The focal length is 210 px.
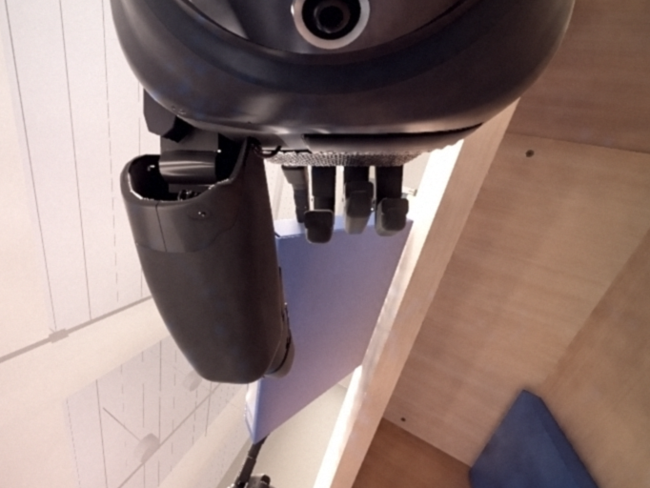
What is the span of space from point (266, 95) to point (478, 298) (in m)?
0.658

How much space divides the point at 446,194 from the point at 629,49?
0.731 ft

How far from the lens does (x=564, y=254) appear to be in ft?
1.497

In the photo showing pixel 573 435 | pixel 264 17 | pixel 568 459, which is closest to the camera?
pixel 264 17

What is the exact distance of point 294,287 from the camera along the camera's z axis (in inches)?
8.54

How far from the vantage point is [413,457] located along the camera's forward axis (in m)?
0.648

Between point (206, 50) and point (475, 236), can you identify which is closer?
point (206, 50)

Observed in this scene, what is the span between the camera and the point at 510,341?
537 millimetres

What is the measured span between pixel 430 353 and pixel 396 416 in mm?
267

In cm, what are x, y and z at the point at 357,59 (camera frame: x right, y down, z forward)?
(0.4, -2.4, 2.6)

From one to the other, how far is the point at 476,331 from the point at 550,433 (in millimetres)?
200

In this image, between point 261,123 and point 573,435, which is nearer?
point 261,123

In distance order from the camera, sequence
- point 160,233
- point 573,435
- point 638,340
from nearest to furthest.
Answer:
point 160,233 → point 638,340 → point 573,435

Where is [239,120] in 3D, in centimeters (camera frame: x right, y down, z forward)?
(-1.6, -2.3, 3.8)

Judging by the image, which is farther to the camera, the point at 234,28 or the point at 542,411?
the point at 542,411

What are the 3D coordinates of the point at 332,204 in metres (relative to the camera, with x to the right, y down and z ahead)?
(0.005, -0.027, 0.138)

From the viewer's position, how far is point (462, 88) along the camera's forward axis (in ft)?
0.104

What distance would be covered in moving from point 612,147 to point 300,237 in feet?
2.015

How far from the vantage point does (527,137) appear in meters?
0.428

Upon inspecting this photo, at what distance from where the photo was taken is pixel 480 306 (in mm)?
541

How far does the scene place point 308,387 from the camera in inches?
13.35

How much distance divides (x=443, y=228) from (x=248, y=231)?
15.3 centimetres

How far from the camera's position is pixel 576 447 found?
42.6 cm
